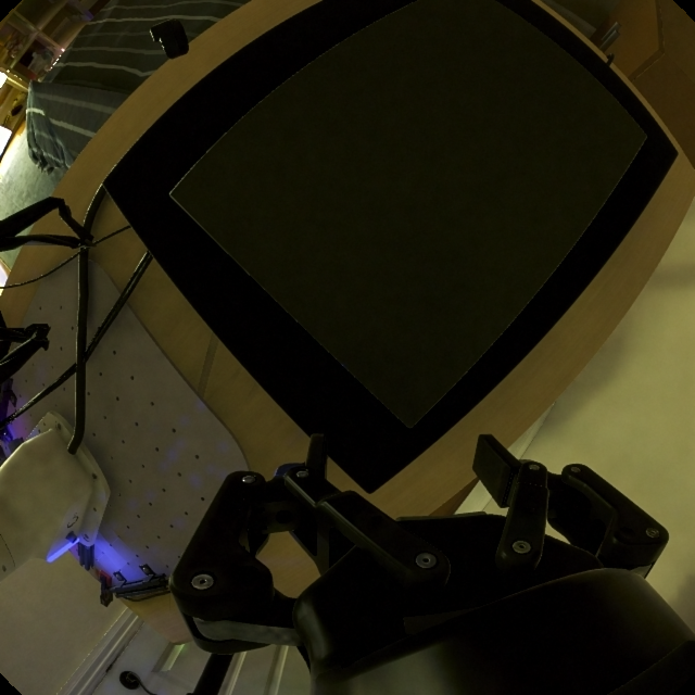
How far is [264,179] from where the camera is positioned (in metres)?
0.185

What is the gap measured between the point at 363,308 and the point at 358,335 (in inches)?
0.61

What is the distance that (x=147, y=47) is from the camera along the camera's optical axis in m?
0.751

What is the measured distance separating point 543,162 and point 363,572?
250 millimetres

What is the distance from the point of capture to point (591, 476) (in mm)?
97

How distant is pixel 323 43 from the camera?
193mm

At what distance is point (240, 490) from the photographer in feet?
0.308

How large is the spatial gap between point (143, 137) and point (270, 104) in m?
0.129

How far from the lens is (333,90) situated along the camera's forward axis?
0.177m

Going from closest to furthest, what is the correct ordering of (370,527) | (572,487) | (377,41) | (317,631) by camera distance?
(317,631), (370,527), (572,487), (377,41)

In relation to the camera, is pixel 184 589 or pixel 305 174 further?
pixel 305 174

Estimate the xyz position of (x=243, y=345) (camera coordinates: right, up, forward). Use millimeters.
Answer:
(-71, 1, 218)

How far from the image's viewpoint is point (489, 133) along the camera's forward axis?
0.574ft

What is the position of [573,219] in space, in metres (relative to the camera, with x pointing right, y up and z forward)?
(0.156, 0.088, 0.177)

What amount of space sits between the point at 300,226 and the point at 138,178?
0.163 meters

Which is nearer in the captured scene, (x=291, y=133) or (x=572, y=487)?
(x=572, y=487)

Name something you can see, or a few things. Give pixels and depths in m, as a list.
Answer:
- laptop (457, 234): 0.183 m

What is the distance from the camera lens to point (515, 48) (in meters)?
0.164
